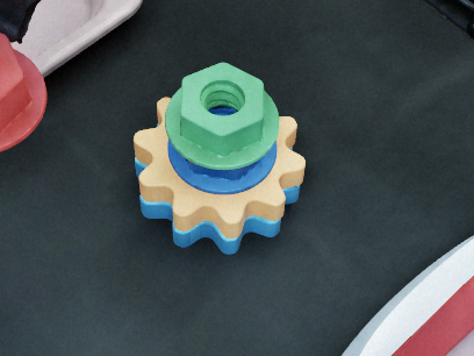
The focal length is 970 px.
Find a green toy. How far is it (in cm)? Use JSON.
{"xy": [185, 134], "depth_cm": 28.5}
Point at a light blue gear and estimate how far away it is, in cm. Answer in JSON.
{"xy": [260, 225], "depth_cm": 31.2}
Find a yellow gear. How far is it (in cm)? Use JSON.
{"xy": [287, 165], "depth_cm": 30.7}
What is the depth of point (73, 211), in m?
0.313
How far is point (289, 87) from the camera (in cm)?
34.7
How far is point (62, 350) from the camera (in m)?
0.291
